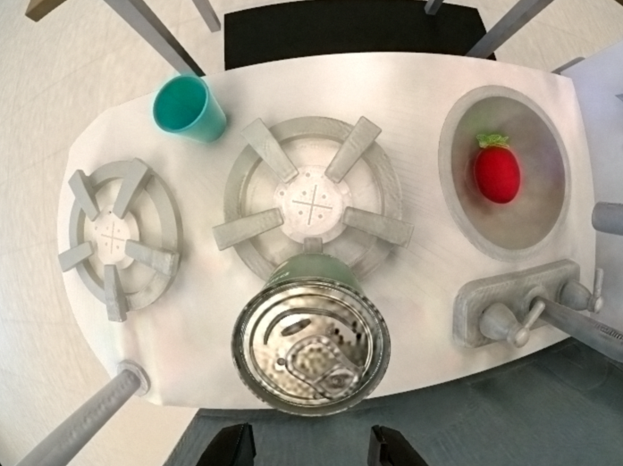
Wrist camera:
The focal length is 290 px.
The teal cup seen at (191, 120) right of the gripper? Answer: no
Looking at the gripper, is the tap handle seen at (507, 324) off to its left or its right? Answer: right
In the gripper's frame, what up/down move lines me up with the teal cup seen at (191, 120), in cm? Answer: up by 18.0 centimeters
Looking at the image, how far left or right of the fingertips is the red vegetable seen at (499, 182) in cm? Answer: right by 16.8 centimeters
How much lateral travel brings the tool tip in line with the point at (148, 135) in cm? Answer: left by 14.1 centimeters
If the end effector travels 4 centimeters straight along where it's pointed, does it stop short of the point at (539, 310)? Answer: yes
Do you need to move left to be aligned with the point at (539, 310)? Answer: no
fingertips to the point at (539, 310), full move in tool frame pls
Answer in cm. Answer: right by 16.4 centimeters, then up by 3.7 centimeters, then forward by 5.8 centimeters
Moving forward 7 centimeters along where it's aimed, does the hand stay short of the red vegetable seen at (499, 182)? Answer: yes
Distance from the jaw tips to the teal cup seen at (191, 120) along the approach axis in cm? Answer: 9.9 centimeters
